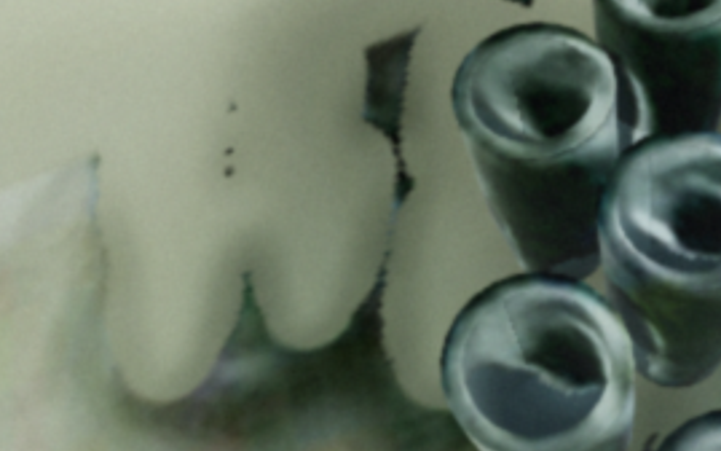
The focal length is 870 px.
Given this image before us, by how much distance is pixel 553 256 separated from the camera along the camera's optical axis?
0.482ft

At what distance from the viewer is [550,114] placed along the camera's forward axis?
0.468 feet

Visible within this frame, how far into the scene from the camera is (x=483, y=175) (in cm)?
13.0

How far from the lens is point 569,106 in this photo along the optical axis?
0.454 feet

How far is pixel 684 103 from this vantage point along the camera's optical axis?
0.443ft

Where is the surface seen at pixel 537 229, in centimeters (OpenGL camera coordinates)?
(2.9, -0.1, -13.7)

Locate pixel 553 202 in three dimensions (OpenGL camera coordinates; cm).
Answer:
(3.0, 0.3, -12.8)

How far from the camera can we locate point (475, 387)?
11.5 cm

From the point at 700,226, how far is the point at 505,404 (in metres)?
0.041

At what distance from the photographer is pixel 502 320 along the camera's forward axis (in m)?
0.114

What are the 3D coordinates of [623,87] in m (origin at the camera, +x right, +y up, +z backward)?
(0.044, 0.023, -0.137)

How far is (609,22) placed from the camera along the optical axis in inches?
4.97

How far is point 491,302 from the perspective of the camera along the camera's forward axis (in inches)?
4.31
